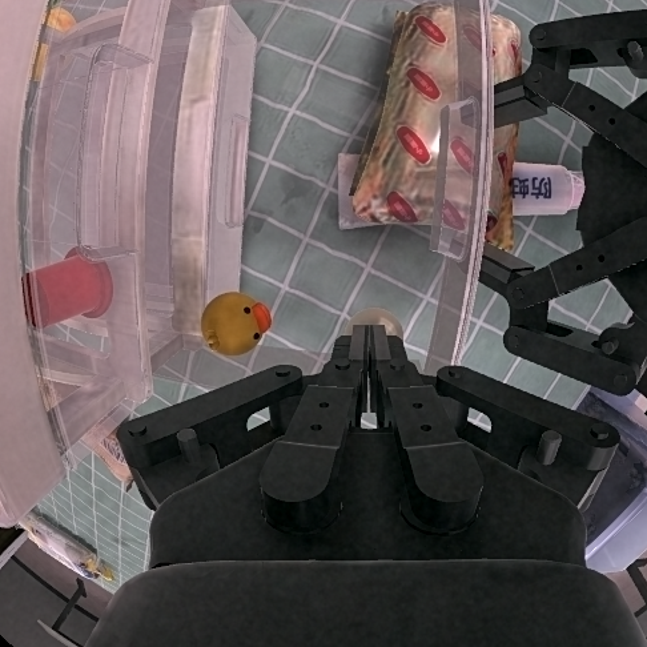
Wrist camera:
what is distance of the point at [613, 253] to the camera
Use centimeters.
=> roughly 8.3 cm
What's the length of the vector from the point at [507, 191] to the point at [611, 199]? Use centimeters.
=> roughly 10.1 cm
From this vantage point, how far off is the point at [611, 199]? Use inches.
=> roughly 3.3 in
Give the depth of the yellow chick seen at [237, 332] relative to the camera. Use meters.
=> roughly 0.160 m
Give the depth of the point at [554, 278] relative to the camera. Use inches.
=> roughly 4.2 in
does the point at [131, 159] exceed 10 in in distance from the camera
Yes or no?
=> no
